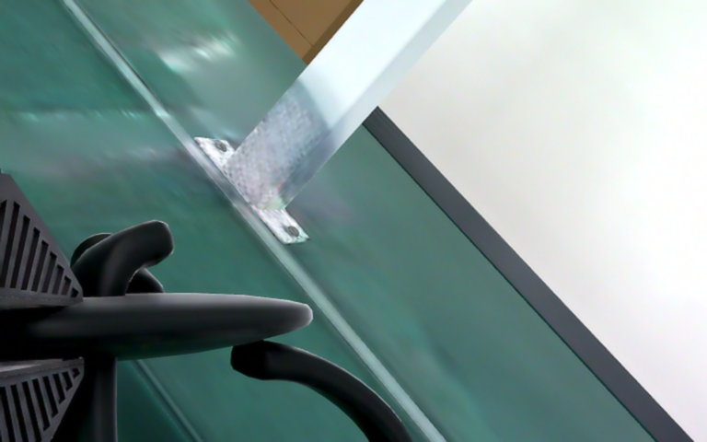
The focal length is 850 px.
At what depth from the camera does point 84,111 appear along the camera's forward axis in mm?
536

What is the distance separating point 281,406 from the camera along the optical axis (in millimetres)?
444

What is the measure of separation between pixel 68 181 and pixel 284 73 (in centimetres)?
52.3

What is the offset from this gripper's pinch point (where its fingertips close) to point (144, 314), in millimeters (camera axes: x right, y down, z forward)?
(28, -5, 2)

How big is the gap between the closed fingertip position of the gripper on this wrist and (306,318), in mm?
91

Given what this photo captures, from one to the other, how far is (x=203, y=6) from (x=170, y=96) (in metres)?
0.298

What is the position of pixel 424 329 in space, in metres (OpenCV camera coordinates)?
(0.057, 0.086, 0.673)

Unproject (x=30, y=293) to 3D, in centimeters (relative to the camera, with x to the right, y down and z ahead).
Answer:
(-6.7, 1.5, 17.6)

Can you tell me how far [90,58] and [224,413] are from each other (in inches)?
12.41

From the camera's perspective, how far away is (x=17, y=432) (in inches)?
6.59

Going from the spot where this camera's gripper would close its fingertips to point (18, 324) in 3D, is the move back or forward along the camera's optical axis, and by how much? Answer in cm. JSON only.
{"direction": "back", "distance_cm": 1.9}

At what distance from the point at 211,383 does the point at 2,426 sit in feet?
0.844

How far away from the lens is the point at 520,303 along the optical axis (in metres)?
0.936

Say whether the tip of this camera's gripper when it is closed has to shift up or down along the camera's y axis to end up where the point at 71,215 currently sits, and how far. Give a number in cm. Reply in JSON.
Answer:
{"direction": "up", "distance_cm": 3.0}

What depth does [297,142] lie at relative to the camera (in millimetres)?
594

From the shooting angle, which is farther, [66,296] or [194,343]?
[194,343]

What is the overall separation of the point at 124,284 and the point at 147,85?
451 millimetres

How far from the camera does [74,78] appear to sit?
562 millimetres

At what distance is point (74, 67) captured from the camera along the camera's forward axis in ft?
1.885

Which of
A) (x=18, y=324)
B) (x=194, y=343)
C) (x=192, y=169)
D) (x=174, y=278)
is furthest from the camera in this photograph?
(x=192, y=169)

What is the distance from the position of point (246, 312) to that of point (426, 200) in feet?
2.480

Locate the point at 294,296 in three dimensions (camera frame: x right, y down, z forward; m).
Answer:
(-0.039, 0.049, 0.552)

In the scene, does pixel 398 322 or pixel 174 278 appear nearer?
pixel 174 278

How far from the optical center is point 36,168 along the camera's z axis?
0.448m

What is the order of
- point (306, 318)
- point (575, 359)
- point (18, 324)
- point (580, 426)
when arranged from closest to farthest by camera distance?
point (18, 324), point (306, 318), point (580, 426), point (575, 359)

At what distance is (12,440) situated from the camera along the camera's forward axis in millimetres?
166

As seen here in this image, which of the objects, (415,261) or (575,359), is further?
(575,359)
